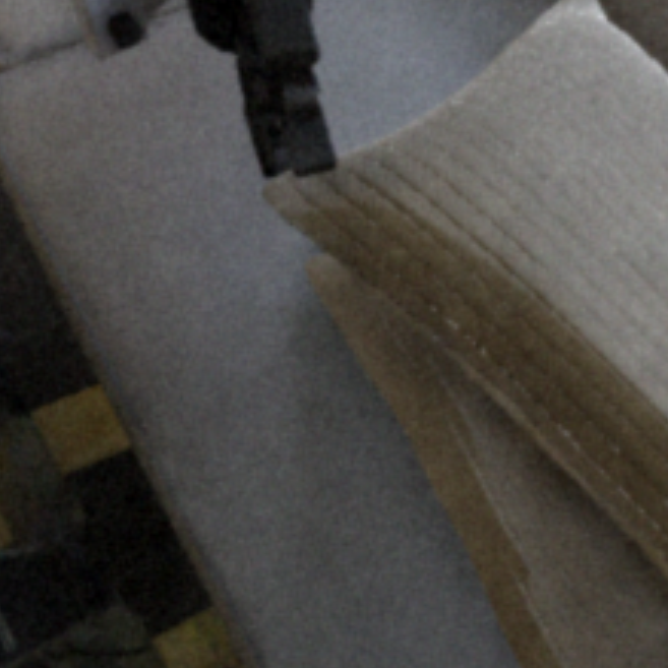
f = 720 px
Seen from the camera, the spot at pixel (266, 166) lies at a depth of 41.7 cm.
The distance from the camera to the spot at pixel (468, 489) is 48.3 cm.
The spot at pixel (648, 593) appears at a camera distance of 43.6 cm.
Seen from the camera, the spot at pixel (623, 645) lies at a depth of 43.3 cm.
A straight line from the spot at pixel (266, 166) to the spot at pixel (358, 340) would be 17.3 cm long.
